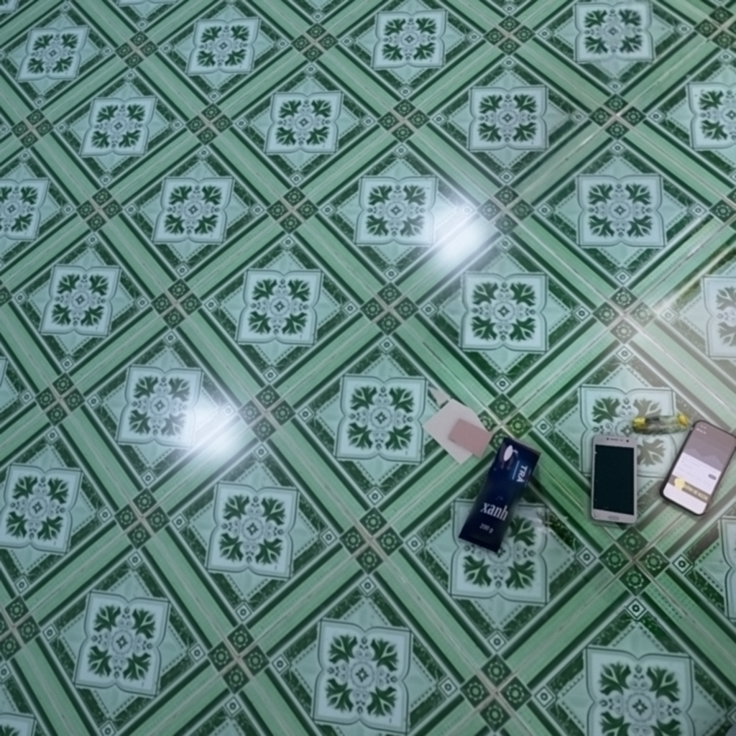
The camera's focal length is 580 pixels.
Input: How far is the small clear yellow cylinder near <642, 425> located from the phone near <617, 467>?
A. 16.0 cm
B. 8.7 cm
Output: B
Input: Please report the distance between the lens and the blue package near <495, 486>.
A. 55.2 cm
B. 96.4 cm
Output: B
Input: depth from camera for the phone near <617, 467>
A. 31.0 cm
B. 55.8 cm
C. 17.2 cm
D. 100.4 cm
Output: D
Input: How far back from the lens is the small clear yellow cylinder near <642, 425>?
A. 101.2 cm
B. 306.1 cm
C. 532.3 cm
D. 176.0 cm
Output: A
